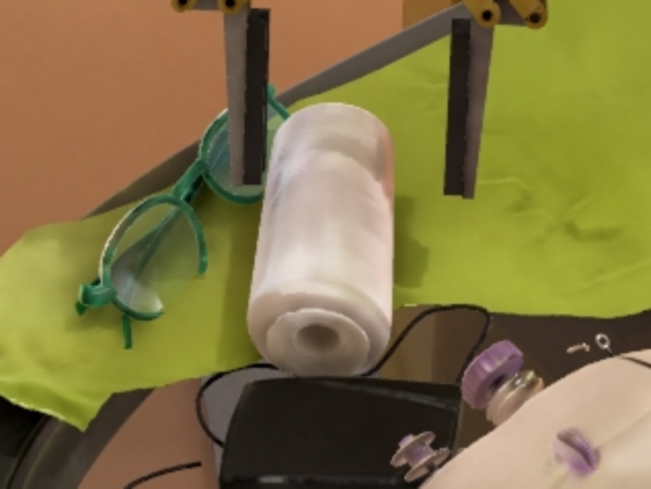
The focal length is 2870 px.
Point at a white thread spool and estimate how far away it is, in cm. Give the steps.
Pixel: (350, 204)
Edge pixels: (258, 238), (391, 240)
Apparent size = sqrt((391 - 258)**2 + (240 - 238)**2) = 133 px
Physical size ~ 5.3 cm
Distance from the camera = focal length * physical size / apparent size = 2870 * 5.3 / 133 = 114.4 cm
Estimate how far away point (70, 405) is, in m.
1.10
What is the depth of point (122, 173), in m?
2.20
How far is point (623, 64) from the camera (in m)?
1.26
